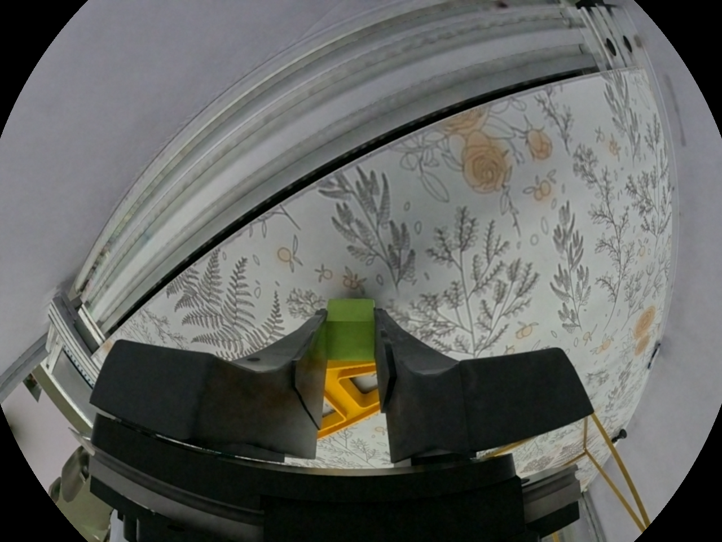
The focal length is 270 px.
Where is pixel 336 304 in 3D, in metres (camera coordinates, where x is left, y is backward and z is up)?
(0.013, -0.142, -0.018)

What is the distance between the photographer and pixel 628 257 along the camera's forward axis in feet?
0.440

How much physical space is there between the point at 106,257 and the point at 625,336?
519 mm

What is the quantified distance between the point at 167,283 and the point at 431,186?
0.826 ft

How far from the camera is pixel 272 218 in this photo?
14.2 cm

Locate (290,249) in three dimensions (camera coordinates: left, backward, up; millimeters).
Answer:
(40, -148, 12)

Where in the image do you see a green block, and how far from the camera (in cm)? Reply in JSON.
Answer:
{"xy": [352, 344], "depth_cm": 13.2}

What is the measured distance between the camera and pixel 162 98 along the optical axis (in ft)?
0.391

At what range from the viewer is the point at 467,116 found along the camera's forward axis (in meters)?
0.114

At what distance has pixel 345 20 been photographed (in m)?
0.126

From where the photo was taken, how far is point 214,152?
0.475ft

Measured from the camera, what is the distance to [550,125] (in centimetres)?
10.9

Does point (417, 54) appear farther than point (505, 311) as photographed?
No

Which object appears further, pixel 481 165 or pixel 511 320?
pixel 511 320

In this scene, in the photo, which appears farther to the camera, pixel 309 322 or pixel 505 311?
pixel 505 311

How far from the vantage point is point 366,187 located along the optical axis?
0.133 m

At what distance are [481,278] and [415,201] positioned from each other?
6.2 centimetres

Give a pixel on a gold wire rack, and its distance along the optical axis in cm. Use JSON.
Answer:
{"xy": [585, 450], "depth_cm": 24.4}

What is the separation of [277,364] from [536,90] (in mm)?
179
